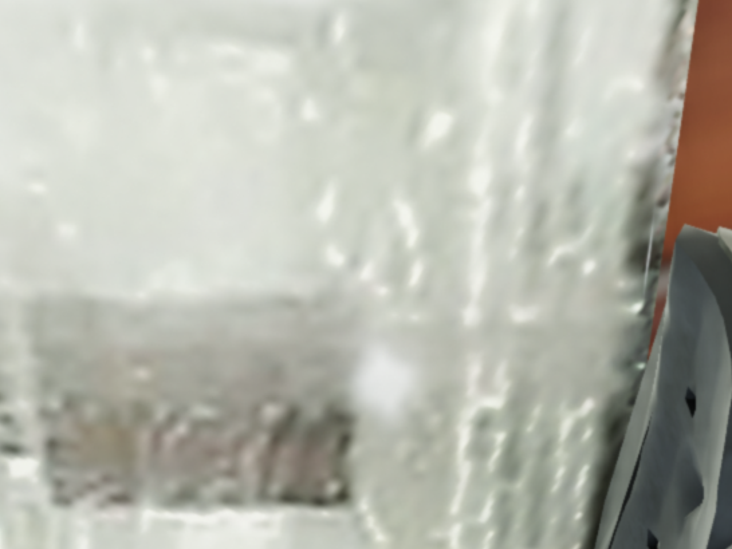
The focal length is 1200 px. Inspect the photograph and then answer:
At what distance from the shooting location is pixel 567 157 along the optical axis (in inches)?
4.24

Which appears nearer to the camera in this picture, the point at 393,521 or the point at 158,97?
the point at 158,97

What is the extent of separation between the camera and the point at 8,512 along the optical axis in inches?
4.80

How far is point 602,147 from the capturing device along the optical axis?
107 millimetres

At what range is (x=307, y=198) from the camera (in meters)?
0.108

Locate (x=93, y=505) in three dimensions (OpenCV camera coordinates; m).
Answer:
(-0.029, 0.024, 0.122)

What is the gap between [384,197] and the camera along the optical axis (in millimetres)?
108

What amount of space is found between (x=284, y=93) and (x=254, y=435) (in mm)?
35

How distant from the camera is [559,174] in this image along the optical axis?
0.108 metres

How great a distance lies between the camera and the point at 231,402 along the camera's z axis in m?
0.117

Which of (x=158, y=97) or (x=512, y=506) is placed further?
(x=512, y=506)

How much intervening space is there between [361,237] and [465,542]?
0.037 metres

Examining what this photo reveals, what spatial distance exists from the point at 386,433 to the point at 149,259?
0.097 feet

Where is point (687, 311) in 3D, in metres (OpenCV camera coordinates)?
(0.024, 0.003, 0.093)

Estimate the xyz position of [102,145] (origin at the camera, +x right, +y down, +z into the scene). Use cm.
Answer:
(-2.3, -1.1, 10.5)

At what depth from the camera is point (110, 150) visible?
10.5 centimetres

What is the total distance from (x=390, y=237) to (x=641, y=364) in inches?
1.12

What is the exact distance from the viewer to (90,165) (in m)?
0.106

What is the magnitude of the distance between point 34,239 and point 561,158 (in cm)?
4.8
